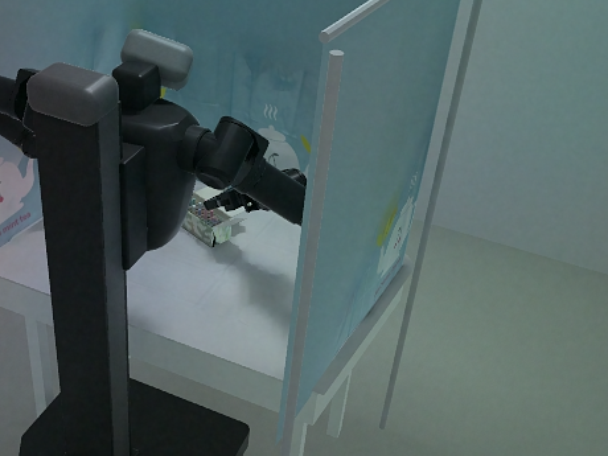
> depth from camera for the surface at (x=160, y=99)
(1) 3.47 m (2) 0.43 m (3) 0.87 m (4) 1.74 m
(4) 1.74 m
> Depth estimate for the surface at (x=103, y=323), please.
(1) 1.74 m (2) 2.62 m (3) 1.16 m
(1) 1.74 m
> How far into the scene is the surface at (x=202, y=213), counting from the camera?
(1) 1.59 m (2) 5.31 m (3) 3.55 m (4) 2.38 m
(4) 2.38 m
